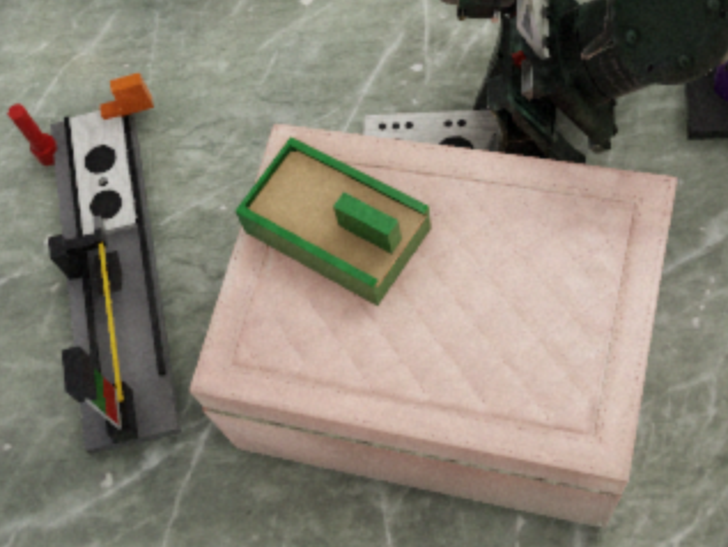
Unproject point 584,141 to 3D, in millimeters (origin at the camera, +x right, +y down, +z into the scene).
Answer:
(147, -87, 690)

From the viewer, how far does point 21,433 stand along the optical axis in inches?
25.43

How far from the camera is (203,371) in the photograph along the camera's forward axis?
53.2 centimetres

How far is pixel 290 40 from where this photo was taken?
0.757 m

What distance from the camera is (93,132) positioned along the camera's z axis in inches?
28.47

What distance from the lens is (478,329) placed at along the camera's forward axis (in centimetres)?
52.5

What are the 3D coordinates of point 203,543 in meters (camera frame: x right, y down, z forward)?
(-0.099, 0.166, 0.600)

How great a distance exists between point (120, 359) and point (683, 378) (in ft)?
1.160

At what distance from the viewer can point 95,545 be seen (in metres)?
0.607

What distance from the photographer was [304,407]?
516 millimetres

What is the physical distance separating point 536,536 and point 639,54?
0.273 meters

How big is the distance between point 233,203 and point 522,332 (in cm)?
26.2

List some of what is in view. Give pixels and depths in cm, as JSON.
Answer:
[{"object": "pink jewelry box", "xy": [437, 394], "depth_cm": 51.2}, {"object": "cover", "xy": [343, 207], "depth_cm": 51.7}, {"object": "case", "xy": [276, 235], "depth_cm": 53.7}]

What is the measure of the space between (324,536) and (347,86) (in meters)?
0.324

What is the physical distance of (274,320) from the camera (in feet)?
1.776
